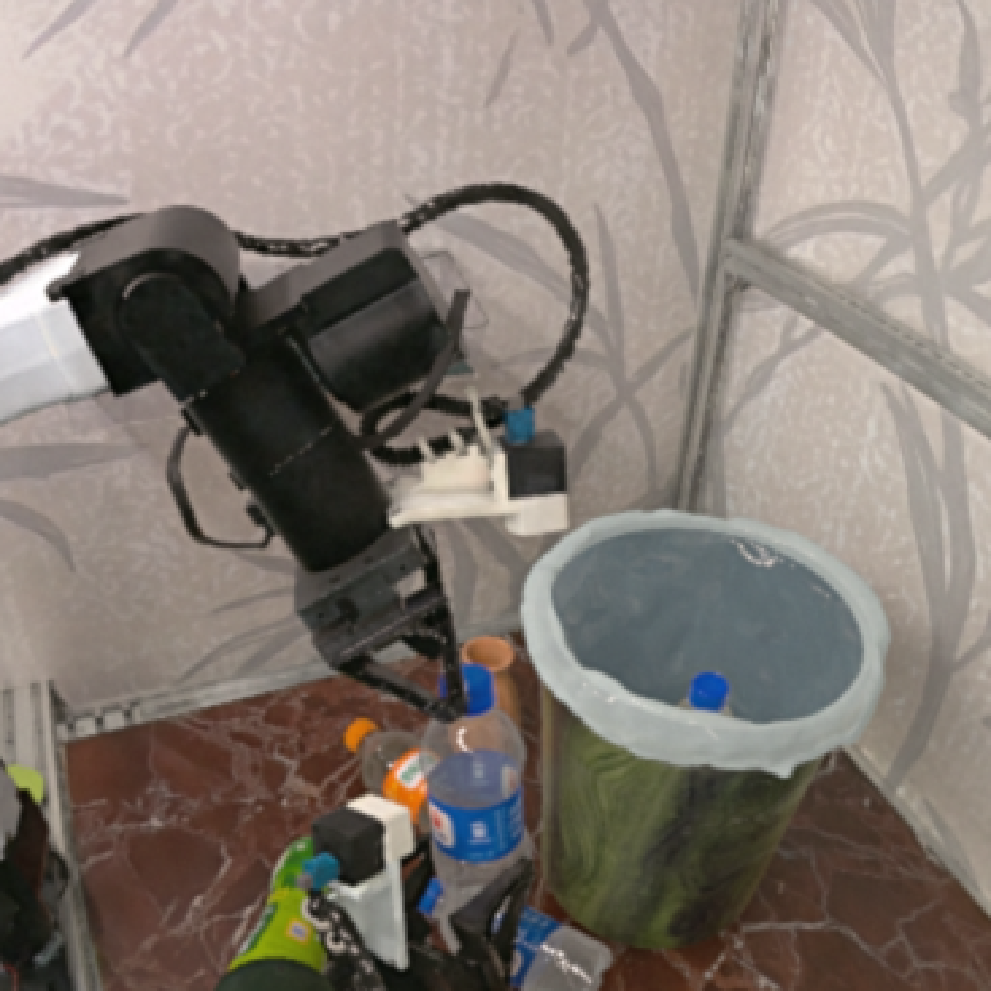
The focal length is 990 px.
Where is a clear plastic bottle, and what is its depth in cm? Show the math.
Location: (463, 770)
Endpoints: (429, 812), (520, 798)
Span in the image = sqrt((520 - 429)**2 + (812 - 798)**2) = 92 px
Physical span ~ 5.3 cm
Depth = focal length * physical span / span in the image = 990 * 5.3 / 92 = 57.0 cm
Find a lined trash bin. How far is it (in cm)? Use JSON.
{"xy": [630, 619], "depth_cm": 74.2}
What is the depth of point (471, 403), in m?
0.465
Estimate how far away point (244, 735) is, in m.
0.902
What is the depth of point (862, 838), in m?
0.833
